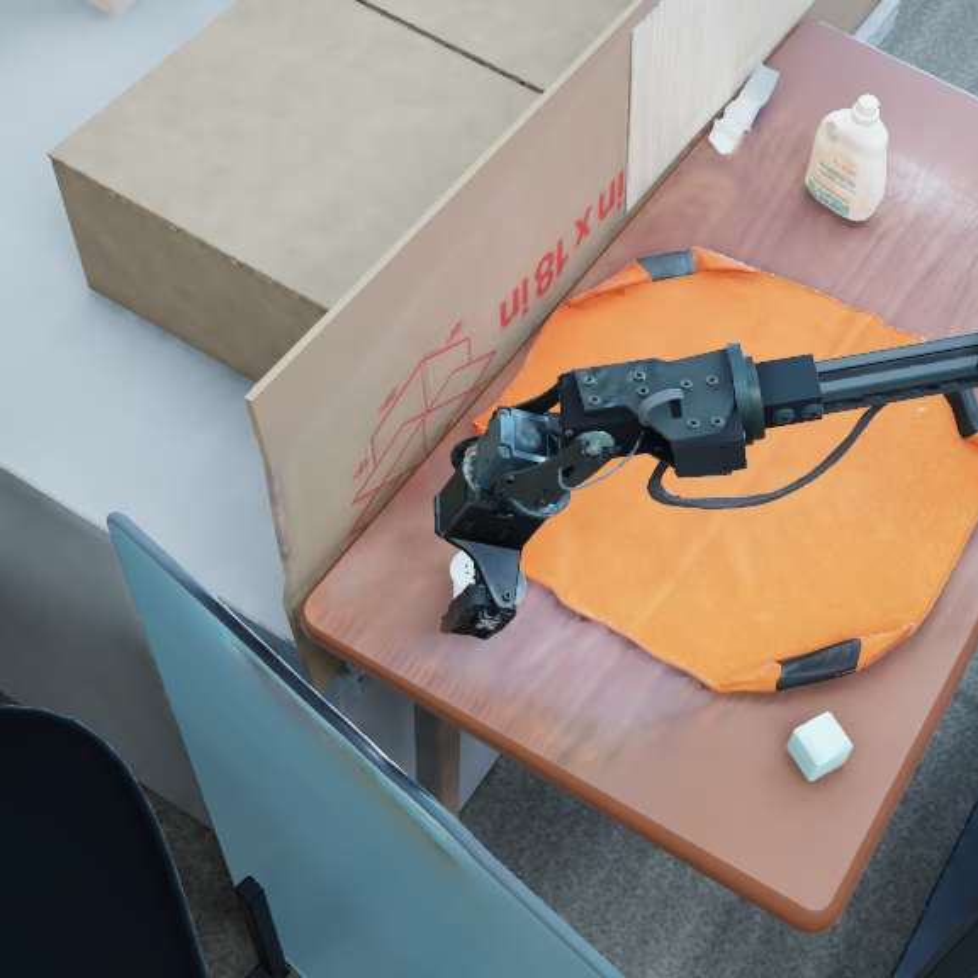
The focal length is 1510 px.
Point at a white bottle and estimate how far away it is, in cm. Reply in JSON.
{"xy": [851, 168], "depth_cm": 104.8}
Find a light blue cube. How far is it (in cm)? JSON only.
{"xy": [810, 751], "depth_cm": 82.5}
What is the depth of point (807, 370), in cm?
71.2
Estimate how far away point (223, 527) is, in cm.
101.8
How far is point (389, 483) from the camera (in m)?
0.914
